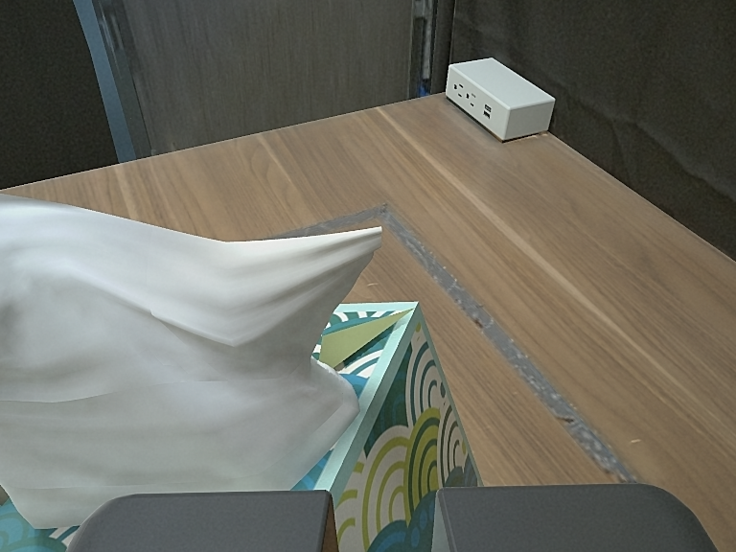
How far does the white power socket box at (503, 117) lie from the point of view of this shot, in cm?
74.4 centimetres.

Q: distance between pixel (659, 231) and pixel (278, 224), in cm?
39.6 centimetres.

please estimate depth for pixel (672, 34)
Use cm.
58.1 centimetres.

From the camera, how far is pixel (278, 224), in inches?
25.1 inches.

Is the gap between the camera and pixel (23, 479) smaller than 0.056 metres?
No.

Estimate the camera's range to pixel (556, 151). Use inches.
29.5 inches.

